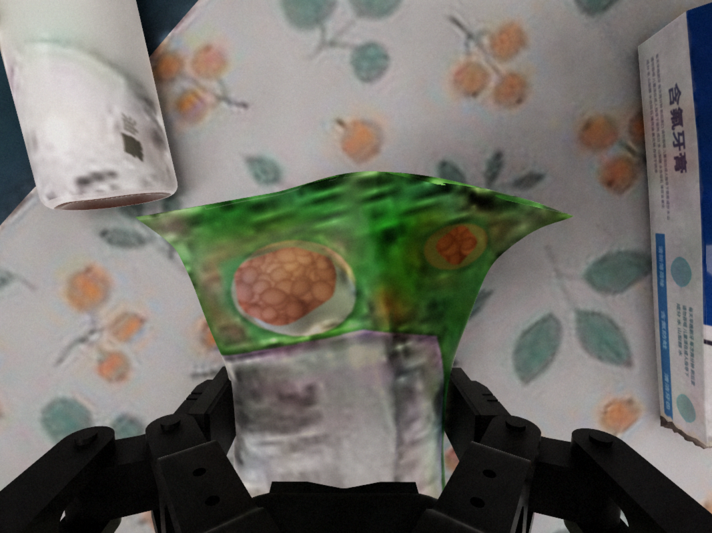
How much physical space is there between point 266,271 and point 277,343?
2.3cm

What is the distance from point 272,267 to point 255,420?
2.10 inches

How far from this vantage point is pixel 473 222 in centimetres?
12.0

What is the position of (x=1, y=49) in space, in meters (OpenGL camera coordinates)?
(-0.153, 0.094, -0.157)

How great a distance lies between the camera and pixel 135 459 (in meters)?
0.09

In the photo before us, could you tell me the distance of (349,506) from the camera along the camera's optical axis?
0.242 feet

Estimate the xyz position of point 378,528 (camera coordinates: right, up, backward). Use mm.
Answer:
(4, -47, -69)

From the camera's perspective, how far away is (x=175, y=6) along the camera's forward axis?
206 millimetres

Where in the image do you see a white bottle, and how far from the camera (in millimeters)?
(73, 98), 154 millimeters

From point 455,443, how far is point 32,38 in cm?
22.6

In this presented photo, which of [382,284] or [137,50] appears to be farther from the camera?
[137,50]

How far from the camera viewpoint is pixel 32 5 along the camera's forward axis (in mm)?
147

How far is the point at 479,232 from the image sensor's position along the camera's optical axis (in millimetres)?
122

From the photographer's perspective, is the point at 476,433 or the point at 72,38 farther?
the point at 72,38

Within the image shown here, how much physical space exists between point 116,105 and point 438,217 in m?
0.15

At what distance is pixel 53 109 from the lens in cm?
15.3

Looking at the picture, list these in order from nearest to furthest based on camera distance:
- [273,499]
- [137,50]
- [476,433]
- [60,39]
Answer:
[273,499]
[476,433]
[60,39]
[137,50]

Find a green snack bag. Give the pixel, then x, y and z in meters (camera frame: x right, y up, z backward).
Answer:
[333, 301], at (-0.007, -0.011, -0.117)

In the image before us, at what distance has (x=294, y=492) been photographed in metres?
0.08
